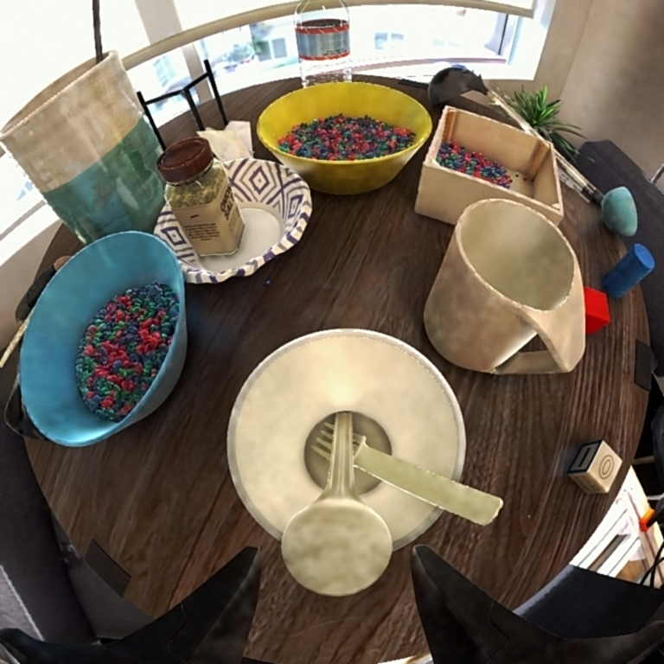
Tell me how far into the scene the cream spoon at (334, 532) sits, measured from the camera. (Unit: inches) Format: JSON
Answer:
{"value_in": 3.6}
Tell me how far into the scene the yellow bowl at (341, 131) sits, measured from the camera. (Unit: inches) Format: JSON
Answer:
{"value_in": 13.0}
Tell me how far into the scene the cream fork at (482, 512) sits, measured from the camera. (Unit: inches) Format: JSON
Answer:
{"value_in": 3.1}
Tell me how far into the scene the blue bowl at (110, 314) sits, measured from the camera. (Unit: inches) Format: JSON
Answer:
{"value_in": 10.1}
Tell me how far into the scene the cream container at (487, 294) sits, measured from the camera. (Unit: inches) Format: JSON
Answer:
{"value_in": 5.8}
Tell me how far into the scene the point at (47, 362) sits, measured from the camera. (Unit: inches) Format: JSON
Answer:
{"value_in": 8.3}
